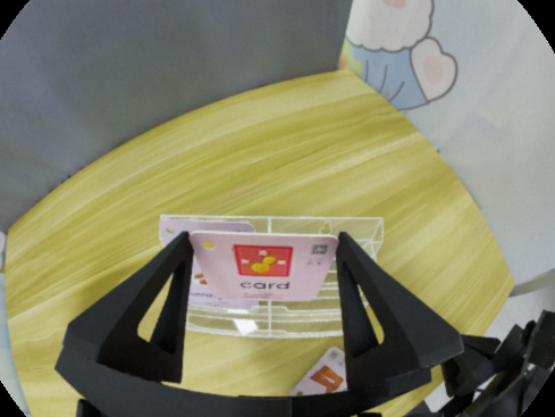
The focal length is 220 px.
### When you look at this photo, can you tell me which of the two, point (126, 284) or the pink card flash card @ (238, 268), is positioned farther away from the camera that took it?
the pink card flash card @ (238, 268)

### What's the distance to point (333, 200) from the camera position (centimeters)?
29.1 centimeters

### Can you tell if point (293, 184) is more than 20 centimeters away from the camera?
yes

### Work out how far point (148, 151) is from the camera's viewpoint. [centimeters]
33.2 centimeters

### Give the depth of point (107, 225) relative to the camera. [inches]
10.7 inches

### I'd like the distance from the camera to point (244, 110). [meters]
0.368 meters

